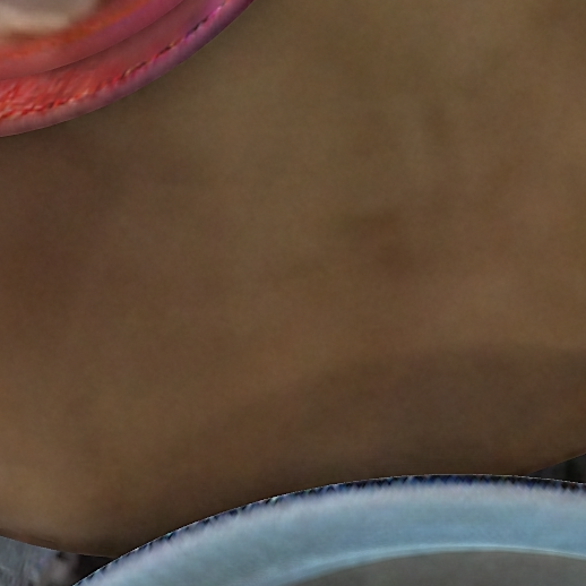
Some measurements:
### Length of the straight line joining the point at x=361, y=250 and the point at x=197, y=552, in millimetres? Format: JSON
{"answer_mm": 68}

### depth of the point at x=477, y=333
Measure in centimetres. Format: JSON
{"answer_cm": 29.8}

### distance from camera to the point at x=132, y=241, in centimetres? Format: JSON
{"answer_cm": 31.3}

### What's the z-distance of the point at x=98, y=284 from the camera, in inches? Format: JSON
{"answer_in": 12.4}

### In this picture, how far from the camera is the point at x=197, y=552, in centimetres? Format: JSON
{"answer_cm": 28.7}

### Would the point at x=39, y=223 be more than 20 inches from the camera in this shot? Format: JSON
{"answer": false}

